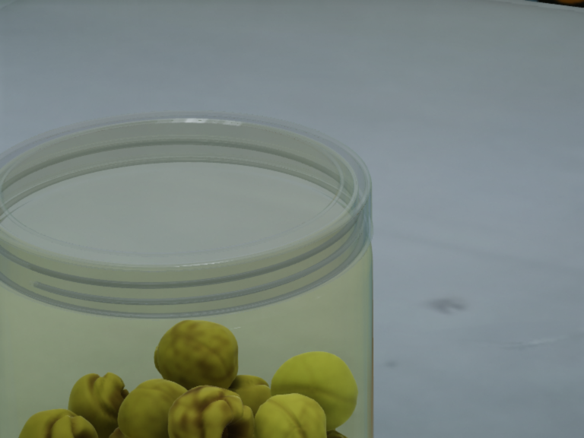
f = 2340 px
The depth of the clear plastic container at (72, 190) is 57.2cm.
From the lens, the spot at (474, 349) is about 75.3cm away.
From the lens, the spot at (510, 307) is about 78.1cm away.
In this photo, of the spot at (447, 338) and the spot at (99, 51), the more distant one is the spot at (99, 51).
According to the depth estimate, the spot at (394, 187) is 87.6cm from the camera.
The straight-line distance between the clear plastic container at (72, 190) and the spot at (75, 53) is 45.2cm.
